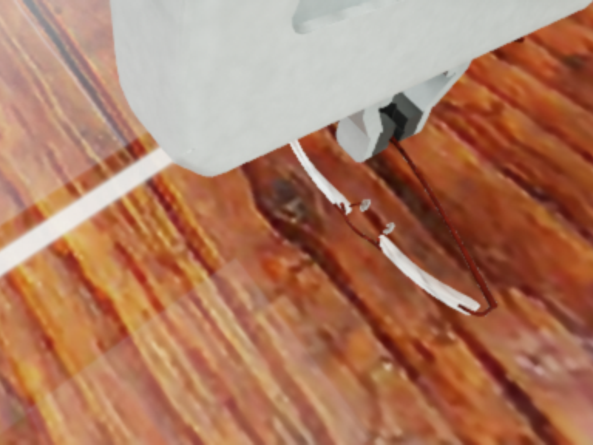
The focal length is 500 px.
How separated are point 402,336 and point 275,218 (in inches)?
3.12

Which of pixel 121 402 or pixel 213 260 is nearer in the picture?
pixel 121 402

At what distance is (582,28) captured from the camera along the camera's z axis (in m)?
0.265

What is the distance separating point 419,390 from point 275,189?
112 millimetres

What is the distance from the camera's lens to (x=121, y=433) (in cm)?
20.6

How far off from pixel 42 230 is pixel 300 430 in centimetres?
15.5

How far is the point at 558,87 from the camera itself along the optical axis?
0.824 feet

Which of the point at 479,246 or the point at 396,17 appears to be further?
the point at 479,246

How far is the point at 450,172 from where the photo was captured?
0.238 metres

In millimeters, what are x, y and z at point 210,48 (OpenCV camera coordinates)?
(-17, -34, 99)

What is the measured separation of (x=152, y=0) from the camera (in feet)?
0.324

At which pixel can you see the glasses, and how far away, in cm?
(391, 251), 20.0 cm

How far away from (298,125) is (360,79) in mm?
22

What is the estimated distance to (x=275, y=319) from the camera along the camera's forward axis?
0.717 feet

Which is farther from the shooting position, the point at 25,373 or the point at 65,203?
the point at 65,203

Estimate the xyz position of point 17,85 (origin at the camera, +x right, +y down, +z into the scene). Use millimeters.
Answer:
(-155, -76, 286)

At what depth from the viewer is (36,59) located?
0.293 meters

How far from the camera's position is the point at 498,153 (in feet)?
0.786
